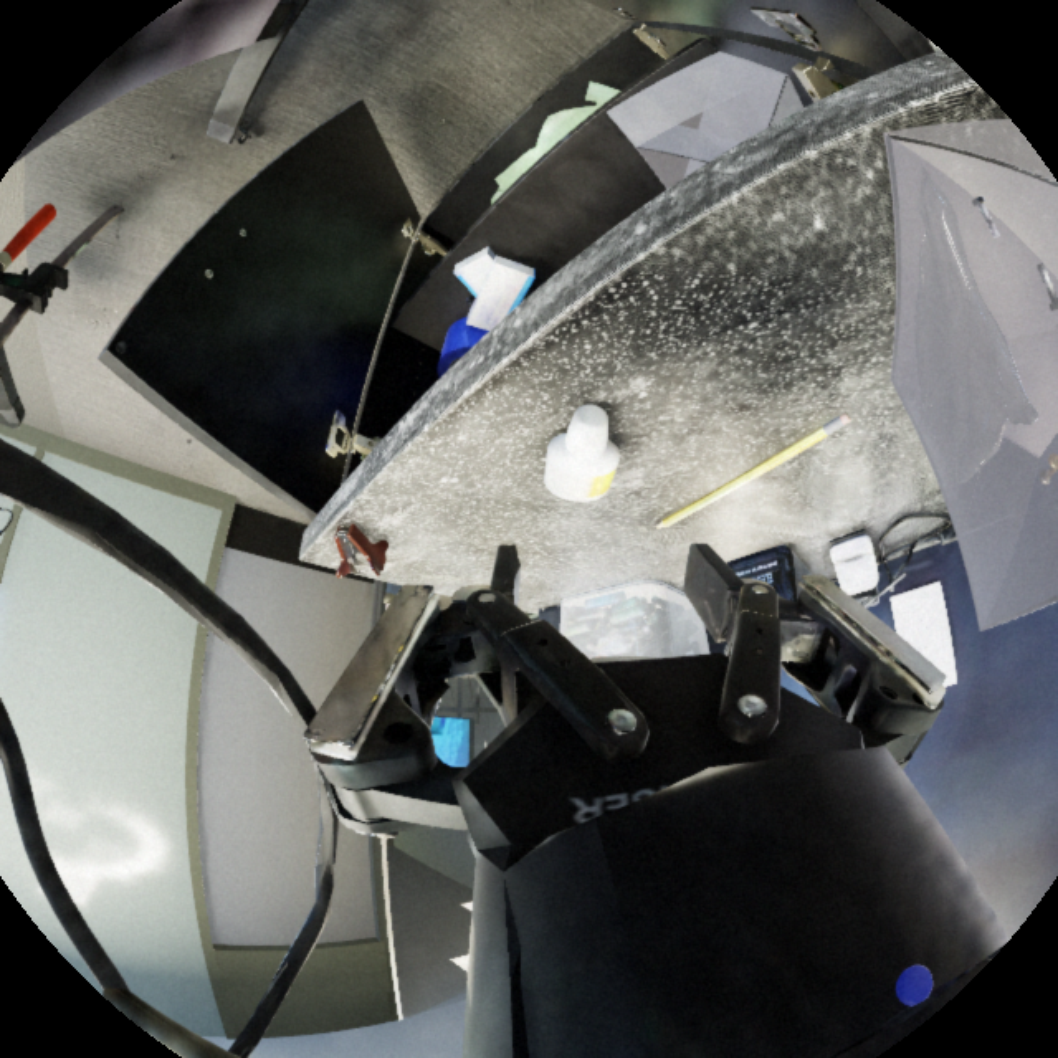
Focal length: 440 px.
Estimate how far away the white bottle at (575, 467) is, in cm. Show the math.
Physical size: about 4.1 cm
Opposite edges: (545, 463), (614, 474)
Size in the image = sqrt((614 - 545)^2 + (474 - 463)^2) = 70 px
Depth = focal length * physical size / size in the image = 440 * 4.1 / 70 = 25.8 cm
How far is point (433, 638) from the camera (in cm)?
11.0
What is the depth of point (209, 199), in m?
0.65
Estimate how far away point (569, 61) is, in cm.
48.5
